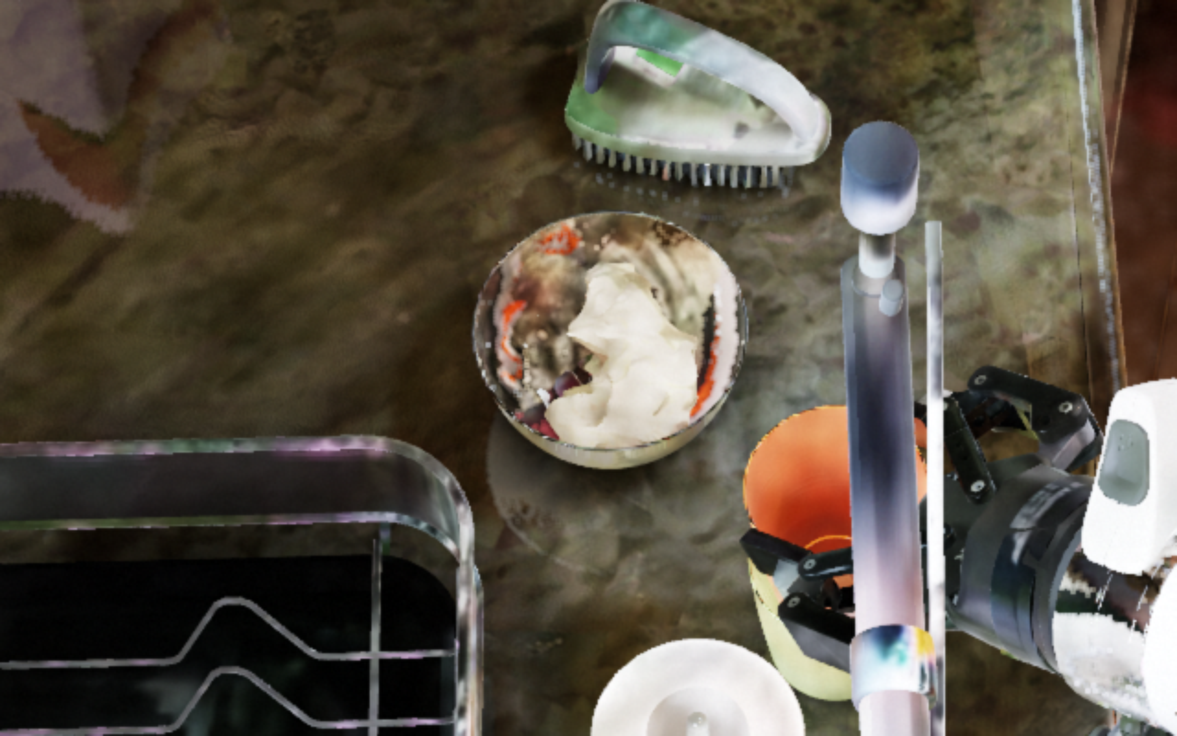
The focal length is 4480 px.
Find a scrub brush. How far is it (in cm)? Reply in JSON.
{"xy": [677, 80], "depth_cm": 207.6}
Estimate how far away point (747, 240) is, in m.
2.07
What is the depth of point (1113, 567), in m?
1.67
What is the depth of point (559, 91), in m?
2.11
